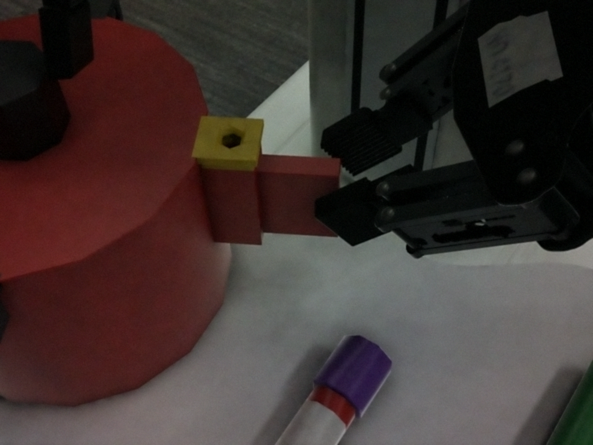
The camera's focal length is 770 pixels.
Depth reading at the purple-capped test tube at column 362, row 371? Use centimetres.
25.4cm.
Depth reading at the surface at column 258, row 182? Use centimetres.
24.5cm.
Depth reading at the surface at column 394, row 262? Use centimetres.
30.4cm.
Depth reading at the surface at column 498, row 419? Use centimetres.
26.3cm.
Depth reading at the surface at column 14, row 132? Use centimetres.
22.2cm.
Depth reading at the surface at column 521, row 25? Use centimetres.
20.6cm.
Is the surface at column 256, row 206 nearer the camera than the surface at column 305, row 320, or is it the reverse?
The surface at column 256, row 206.
Based on this photo, what's the distance between the purple-capped test tube at column 362, row 371 and the surface at column 256, row 206? Use centimetres.
6.5cm.
